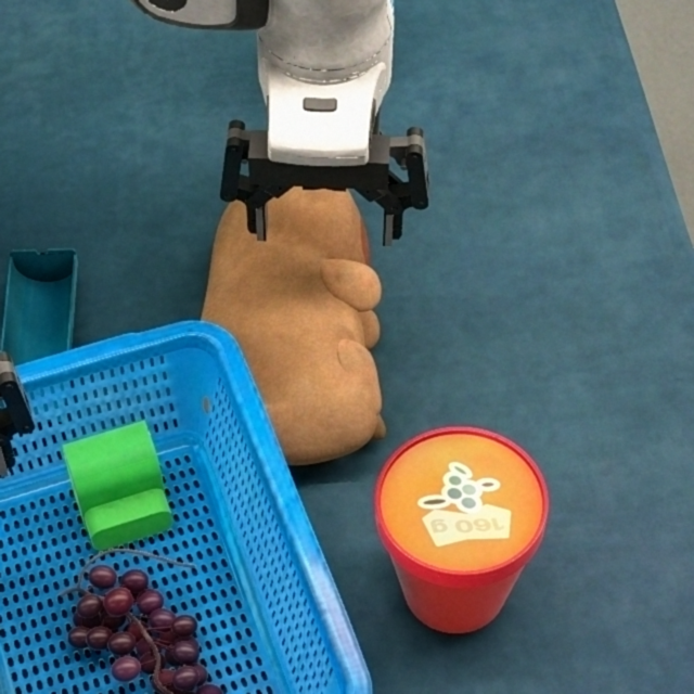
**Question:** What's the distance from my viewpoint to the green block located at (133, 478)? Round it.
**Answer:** 1.3 metres

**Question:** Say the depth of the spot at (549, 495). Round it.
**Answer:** 1.3 metres

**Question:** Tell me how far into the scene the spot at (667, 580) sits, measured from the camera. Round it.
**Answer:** 1.3 metres

